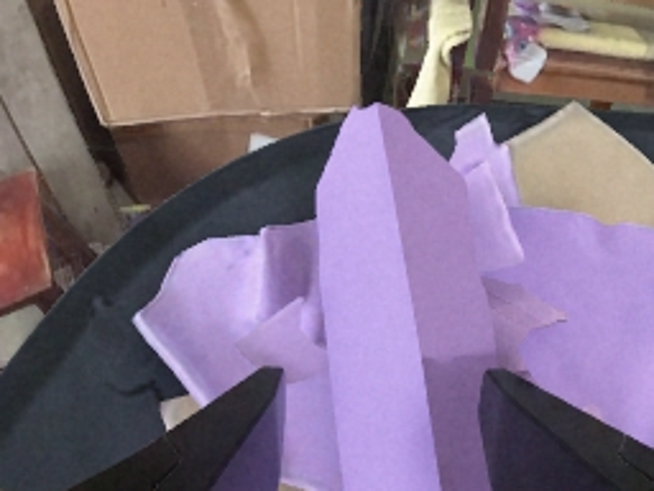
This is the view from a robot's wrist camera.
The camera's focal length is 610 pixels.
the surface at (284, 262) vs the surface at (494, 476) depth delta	3.5 inches.
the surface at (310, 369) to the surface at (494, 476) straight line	3.0 inches.
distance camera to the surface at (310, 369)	6.4 inches.
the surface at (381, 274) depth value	5.6 inches.
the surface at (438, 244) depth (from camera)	5.9 inches.
